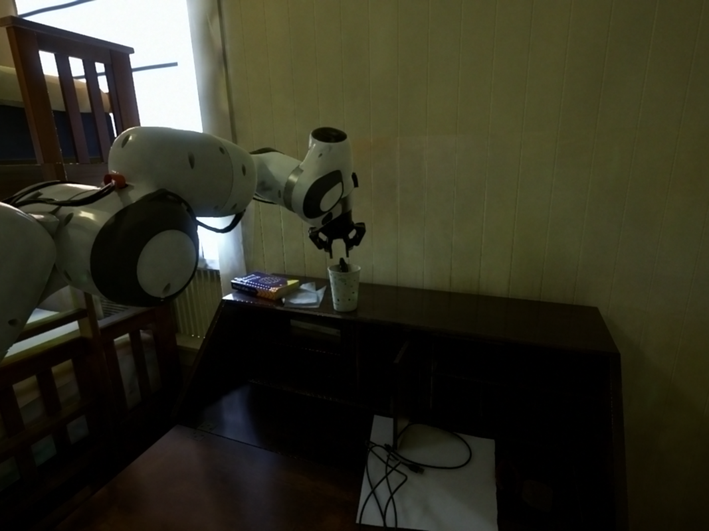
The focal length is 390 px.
Distance between the black cable located at [418, 468] and the cabinet door located at [406, 368] please
(1) 793 mm
(2) 106 mm
(3) 208 mm
(4) 406 mm
=> (3)
Estimate the distance from the camera to the black cable located at [418, 468].
(1) 99 mm
(2) 409 mm
(3) 201 mm
(4) 834 mm
=> (4)
Give me the range from the camera to the purple book located at [252, 280].
(1) 656 mm
(2) 1218 mm
=> (2)
How far into the scene is the point at [58, 301], counting from the camera?
(1) 4089 mm
(2) 1936 mm
(3) 8637 mm
(4) 916 mm
=> (2)
Need depth of the white patterned paper cup located at [348, 290] from the camera.
(1) 1018 mm
(2) 484 mm
(3) 2142 mm
=> (1)
Please estimate how far the purple book located at [252, 280] lies from the white patterned paper cup located at [348, 290].
(1) 202 mm
(2) 114 mm
(3) 360 mm
=> (3)
